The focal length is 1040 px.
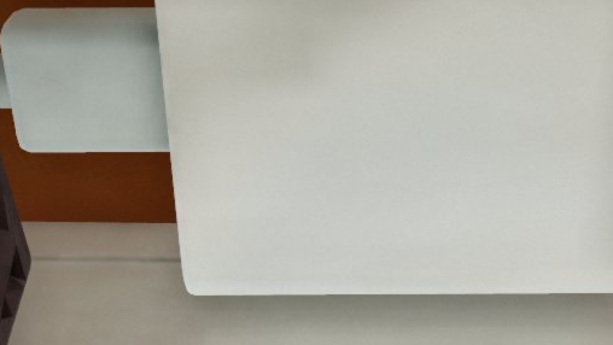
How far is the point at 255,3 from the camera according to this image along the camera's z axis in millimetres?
89

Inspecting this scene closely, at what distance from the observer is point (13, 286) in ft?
0.283

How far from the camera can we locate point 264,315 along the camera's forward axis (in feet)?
0.373

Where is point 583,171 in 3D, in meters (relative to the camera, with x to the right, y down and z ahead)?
(0.026, 0.000, 0.096)

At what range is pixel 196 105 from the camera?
0.094 metres

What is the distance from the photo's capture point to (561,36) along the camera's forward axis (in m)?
0.089

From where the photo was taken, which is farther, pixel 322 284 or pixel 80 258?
pixel 80 258

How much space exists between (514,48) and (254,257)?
32 mm

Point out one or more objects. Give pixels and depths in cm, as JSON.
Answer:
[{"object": "white charger", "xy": [282, 47], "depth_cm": 9.1}]

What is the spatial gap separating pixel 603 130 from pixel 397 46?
0.021 metres

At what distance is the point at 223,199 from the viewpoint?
9.8 cm

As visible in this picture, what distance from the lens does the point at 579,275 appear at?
0.333 feet

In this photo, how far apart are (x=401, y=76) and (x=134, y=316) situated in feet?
0.139

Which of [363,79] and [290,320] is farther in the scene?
[290,320]

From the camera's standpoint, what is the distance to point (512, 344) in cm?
10.9

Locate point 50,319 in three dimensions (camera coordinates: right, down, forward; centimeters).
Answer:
(-2.7, 1.6, 11.4)

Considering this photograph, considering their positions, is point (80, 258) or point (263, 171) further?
point (80, 258)
